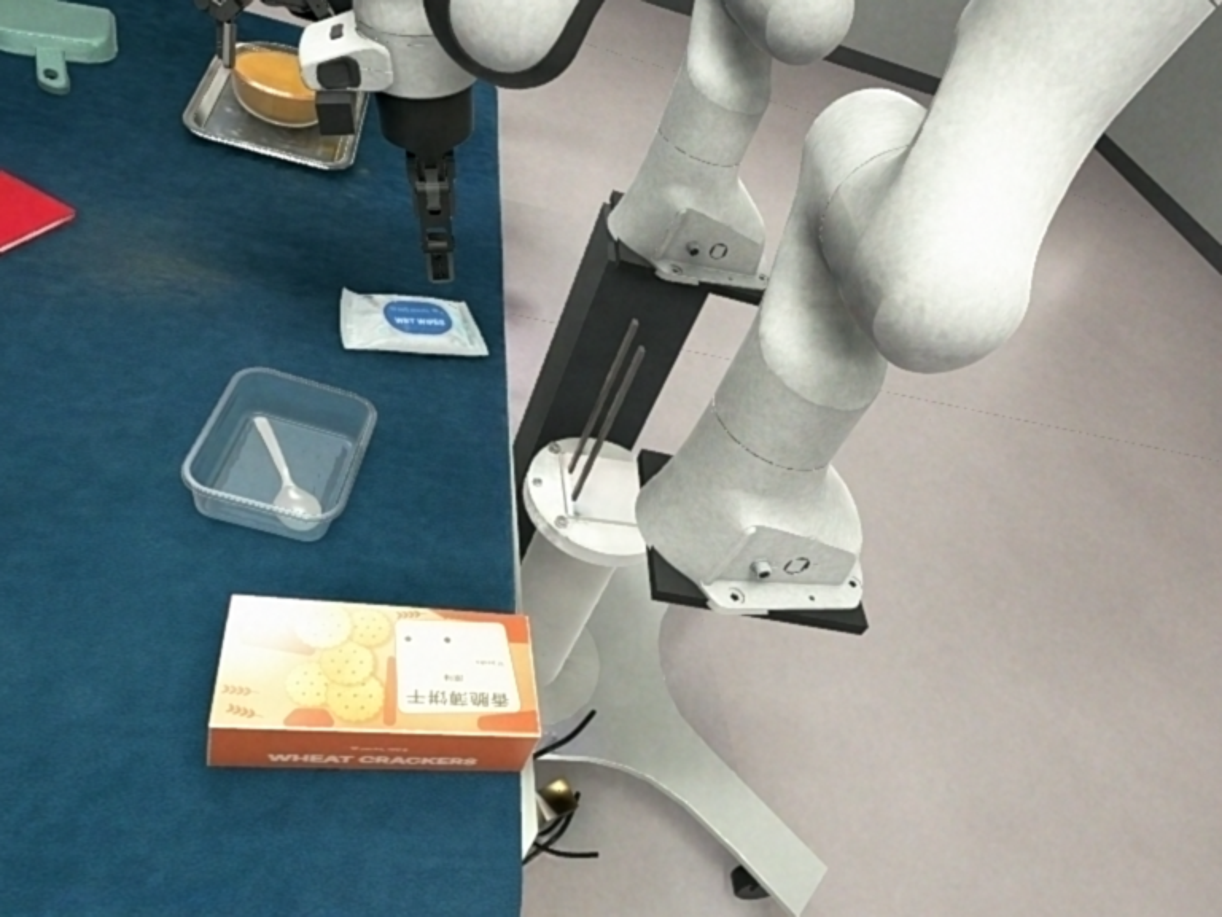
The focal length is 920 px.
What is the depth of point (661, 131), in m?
1.09
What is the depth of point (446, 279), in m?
0.79
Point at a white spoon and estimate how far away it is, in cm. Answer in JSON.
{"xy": [309, 505], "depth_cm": 71.6}
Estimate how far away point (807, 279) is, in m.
0.68
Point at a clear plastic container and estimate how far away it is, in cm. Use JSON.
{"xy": [336, 425], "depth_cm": 78.0}
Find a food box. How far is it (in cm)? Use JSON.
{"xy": [460, 714], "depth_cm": 58.8}
